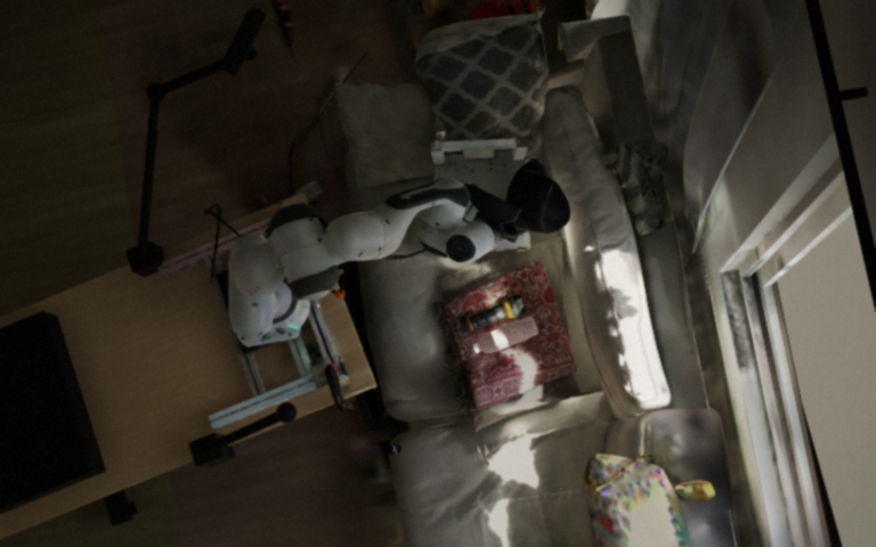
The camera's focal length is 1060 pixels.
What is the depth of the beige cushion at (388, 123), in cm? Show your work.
Real span ~ 31.0 cm
Edges: (381, 84), (399, 179)
Span in the image = sqrt((399 - 381)**2 + (179 - 84)**2) = 97 px
Depth = focal length * real span / span in the image = 1060 * 31.0 / 97 = 338.8 cm
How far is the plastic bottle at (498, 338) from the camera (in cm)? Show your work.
Real span ~ 18.5 cm
Edges: (478, 347), (536, 324)
Span in the image = sqrt((536 - 478)**2 + (347 - 324)**2) = 62 px
Depth = focal length * real span / span in the image = 1060 * 18.5 / 62 = 316.3 cm
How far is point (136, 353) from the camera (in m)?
3.039
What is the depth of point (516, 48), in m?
3.170
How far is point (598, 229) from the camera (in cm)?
296.8
